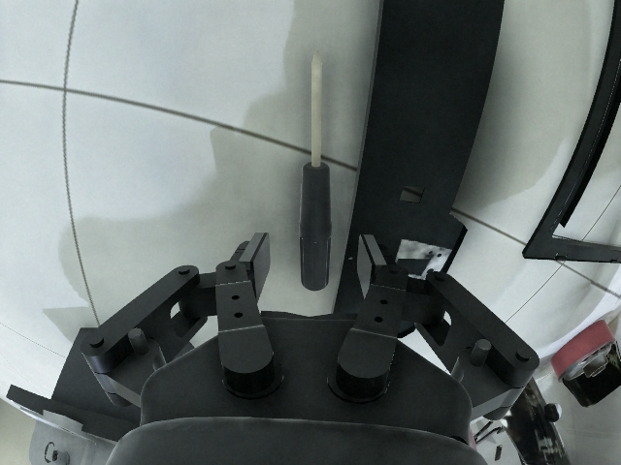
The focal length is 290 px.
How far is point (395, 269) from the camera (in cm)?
11.0
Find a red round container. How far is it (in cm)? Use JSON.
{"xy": [590, 354], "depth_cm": 28.7}
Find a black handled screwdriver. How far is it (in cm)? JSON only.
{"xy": [310, 275], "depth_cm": 16.9}
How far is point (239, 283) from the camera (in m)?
0.093
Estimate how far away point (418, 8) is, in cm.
9.5
